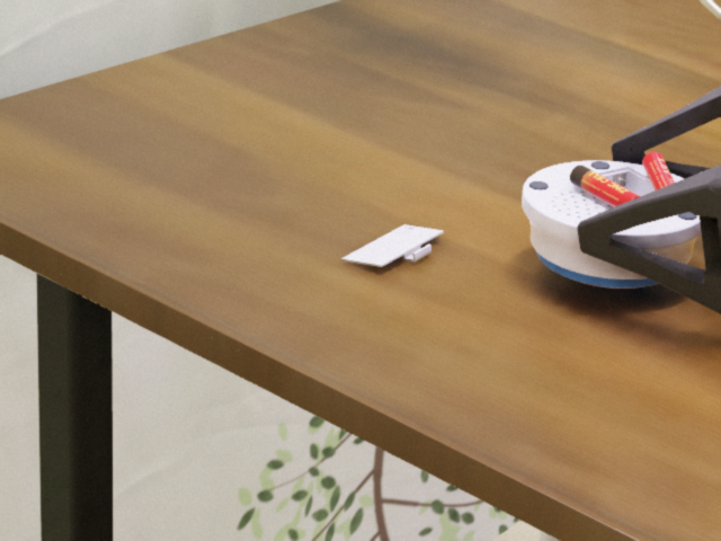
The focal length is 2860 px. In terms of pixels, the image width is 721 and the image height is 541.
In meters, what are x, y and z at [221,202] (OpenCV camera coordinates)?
(-0.070, -0.034, 1.442)

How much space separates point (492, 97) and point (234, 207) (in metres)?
0.21

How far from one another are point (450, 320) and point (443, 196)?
0.480ft

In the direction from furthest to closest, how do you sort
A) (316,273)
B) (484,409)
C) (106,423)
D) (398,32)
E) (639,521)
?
(398,32), (106,423), (316,273), (484,409), (639,521)

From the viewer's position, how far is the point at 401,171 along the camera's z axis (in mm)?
1485

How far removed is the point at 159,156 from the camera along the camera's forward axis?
4.904 feet

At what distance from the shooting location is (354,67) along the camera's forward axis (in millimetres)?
1624

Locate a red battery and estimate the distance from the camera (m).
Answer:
(657, 162), 1.372 m

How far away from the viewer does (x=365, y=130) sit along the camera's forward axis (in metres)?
1.54

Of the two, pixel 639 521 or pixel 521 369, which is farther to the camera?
pixel 521 369

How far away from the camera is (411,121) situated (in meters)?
1.55

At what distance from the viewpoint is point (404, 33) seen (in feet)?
5.51

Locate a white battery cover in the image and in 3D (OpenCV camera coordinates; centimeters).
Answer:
[388,253], at (1.3, -0.8, 138.2)

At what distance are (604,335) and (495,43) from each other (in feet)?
1.28

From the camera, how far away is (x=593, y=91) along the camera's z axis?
160.0 centimetres

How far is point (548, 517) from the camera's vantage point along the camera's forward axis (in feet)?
3.87

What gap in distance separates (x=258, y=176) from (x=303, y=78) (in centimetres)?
14.6

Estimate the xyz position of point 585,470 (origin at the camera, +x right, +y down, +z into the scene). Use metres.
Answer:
(0.094, 0.084, 1.196)

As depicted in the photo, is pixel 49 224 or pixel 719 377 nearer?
pixel 719 377
